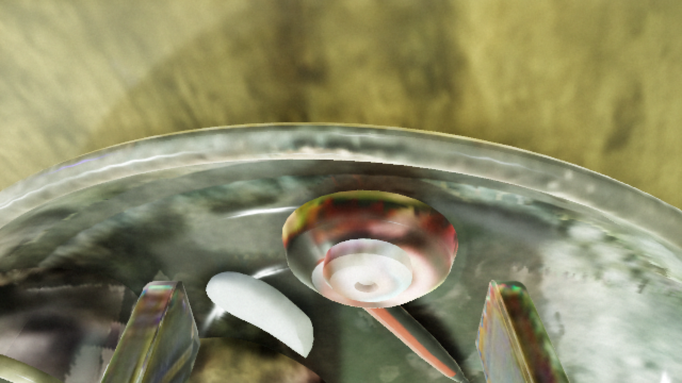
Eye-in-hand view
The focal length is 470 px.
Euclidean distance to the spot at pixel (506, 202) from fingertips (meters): 0.050
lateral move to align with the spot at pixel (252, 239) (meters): left 0.026
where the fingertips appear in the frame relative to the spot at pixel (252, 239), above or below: below
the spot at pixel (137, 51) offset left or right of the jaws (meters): left 0.052
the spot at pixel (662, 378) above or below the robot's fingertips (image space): below
